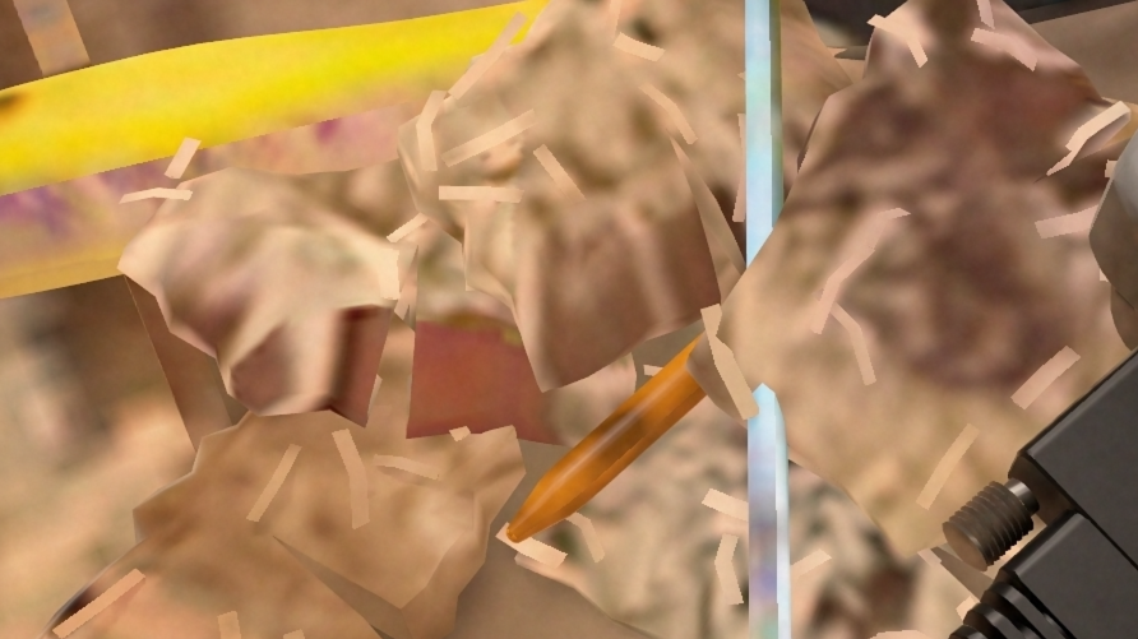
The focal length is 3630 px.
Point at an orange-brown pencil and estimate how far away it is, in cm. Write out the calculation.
Pixel: (572, 472)
Opposite edges: (509, 539), (691, 376)
Span in the image = √((691 - 509)² + (539 - 376)²) = 244 px
Physical span ≈ 3.8 cm
Depth = focal length × physical span / span in the image = 3630 × 3.8 / 244 = 56.5 cm
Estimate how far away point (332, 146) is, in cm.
59.3
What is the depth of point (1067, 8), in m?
0.601
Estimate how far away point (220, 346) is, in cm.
57.2
